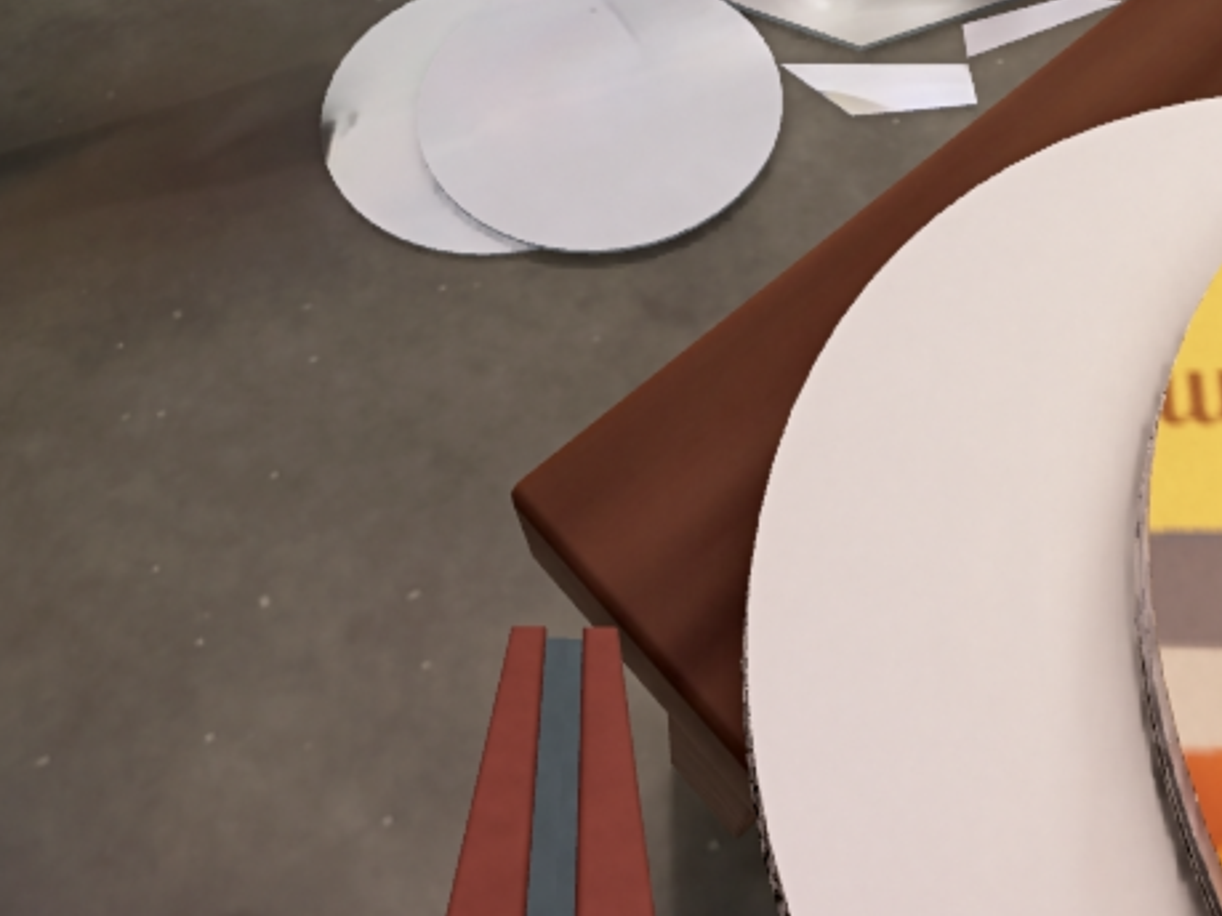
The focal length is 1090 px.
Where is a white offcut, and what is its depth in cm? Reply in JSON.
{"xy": [882, 89], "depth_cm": 60.6}
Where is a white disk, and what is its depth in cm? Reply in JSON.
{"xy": [680, 75], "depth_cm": 61.3}
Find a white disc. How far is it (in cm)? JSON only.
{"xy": [1210, 864], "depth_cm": 12.7}
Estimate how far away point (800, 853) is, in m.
0.137
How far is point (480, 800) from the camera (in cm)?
10.9
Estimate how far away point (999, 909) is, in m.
0.133
